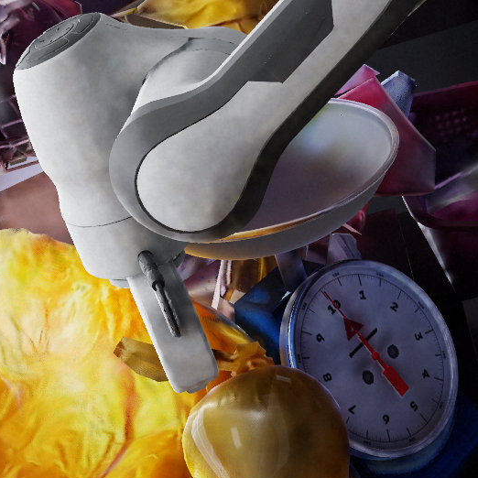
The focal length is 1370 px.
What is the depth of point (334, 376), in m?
1.293
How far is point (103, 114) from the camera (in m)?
0.930
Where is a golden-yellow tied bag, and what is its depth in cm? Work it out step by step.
Pixel: (237, 452)
Opposite edges: (183, 434), (348, 434)
Apparent size = 348 - 183 = 165 px
True size: about 13.0 cm
Distance = focal length * true size / apparent size = 1370 * 13.0 / 165 = 107.9 cm
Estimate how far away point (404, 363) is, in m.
1.338
